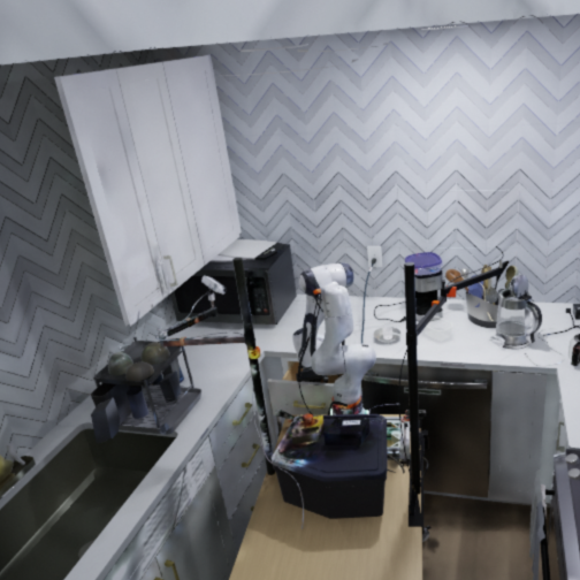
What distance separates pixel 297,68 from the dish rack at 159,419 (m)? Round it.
~1.7m.
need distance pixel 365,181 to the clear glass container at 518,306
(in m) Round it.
~1.0m.
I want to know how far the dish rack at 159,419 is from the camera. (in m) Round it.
~2.4m.
